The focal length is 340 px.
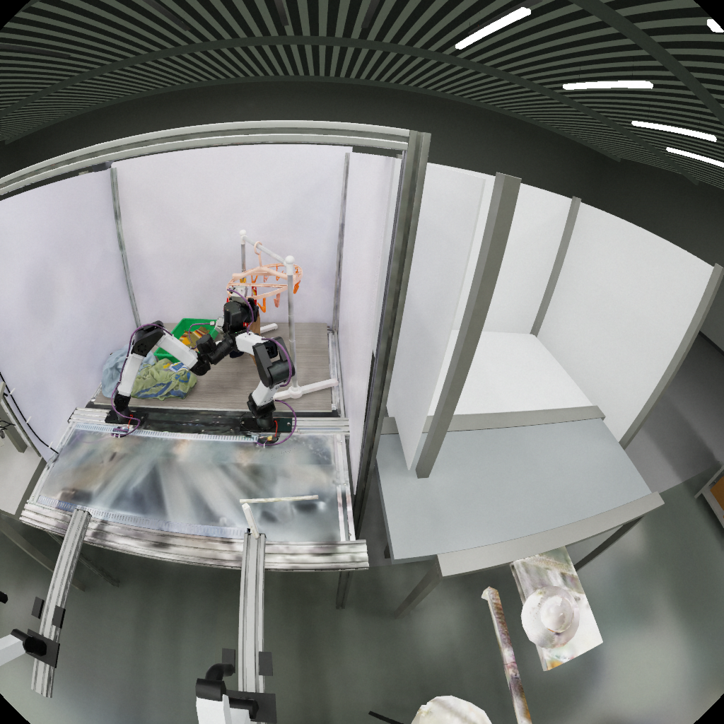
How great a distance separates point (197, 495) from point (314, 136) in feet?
3.394

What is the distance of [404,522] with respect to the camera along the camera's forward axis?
95.6 cm

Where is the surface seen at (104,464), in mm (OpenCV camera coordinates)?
(-939, 376, 948)

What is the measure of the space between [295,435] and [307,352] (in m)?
0.543

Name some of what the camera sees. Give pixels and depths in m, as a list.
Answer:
- pink round clip hanger (269, 271): 1.328 m
- green garment (176, 377): 1.325 m

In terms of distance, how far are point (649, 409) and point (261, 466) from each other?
1.630m

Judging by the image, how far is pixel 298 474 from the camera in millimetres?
1070

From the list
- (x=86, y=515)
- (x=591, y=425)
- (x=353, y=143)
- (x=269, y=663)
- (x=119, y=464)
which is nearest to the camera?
(x=353, y=143)

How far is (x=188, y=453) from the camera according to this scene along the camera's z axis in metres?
1.069

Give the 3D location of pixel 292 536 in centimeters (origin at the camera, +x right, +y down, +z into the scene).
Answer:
(-20.3, 50.8, 88.2)

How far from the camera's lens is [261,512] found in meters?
0.932

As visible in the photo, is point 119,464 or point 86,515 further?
point 119,464

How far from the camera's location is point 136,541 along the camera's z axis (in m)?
0.762

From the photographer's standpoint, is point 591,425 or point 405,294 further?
point 591,425

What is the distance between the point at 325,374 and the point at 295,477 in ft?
1.875

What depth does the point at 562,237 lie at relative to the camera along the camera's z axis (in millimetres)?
1698

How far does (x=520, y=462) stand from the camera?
1181mm

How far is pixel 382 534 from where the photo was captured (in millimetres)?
1663
